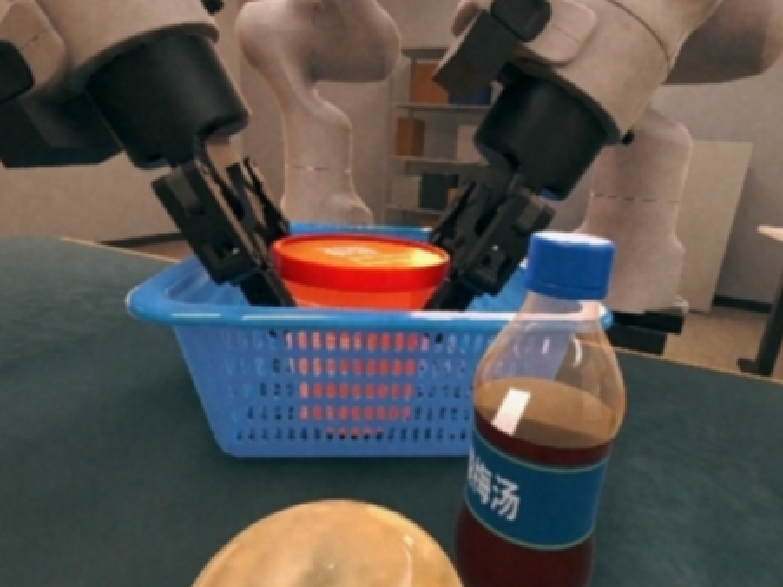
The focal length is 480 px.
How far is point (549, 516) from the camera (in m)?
0.18
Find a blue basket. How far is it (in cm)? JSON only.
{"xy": [238, 351], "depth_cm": 25.1}
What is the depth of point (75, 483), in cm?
26.1
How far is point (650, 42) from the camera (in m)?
0.26
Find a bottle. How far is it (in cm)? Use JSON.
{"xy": [540, 422], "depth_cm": 16.5}
